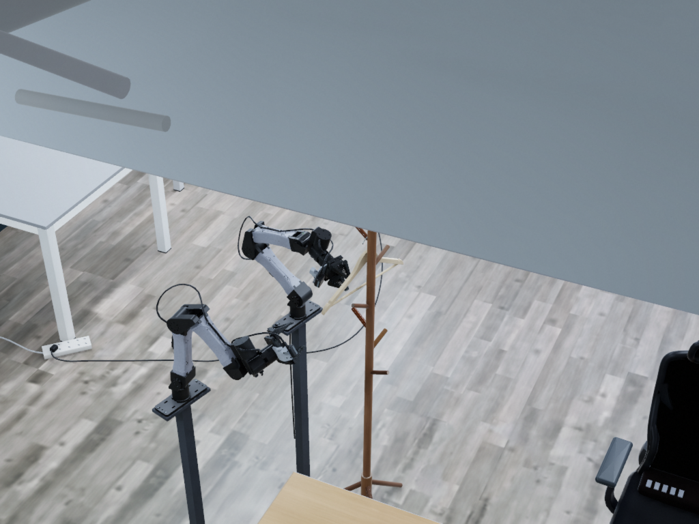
Given point x=338, y=494 and point x=66, y=410, return the one farther from the camera.

point x=66, y=410

Given point x=224, y=464 and the light wooden clothes hanger at x=355, y=271, return the one farther from the camera.

point x=224, y=464

Given point x=272, y=417 and the brown wooden coat rack at x=368, y=365, return the one farther from the camera.

point x=272, y=417

